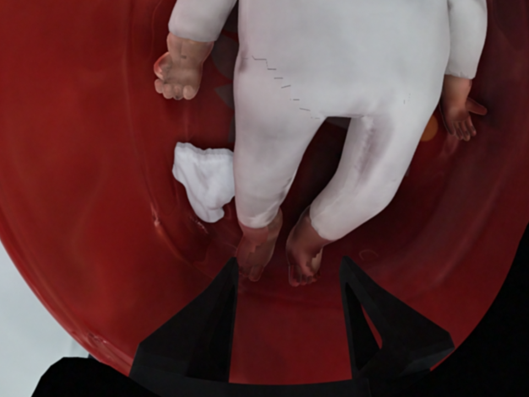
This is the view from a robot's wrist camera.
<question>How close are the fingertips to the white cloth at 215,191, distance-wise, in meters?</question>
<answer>approx. 0.149 meters</answer>
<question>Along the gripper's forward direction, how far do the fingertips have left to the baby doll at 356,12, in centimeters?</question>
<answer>approx. 4.2 centimeters</answer>
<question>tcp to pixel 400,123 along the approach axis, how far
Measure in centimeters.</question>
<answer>approx. 4.0 centimeters</answer>
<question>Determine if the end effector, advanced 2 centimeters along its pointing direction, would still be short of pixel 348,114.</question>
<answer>yes</answer>
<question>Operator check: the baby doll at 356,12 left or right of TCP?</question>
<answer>right</answer>
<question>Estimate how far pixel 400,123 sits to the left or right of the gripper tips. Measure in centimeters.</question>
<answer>right by 6.7 centimeters</answer>
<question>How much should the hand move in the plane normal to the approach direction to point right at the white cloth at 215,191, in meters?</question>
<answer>left by 0.072 meters / down by 0.031 meters</answer>
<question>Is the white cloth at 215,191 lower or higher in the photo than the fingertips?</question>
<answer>higher</answer>
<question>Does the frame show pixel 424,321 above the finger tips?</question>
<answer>no</answer>
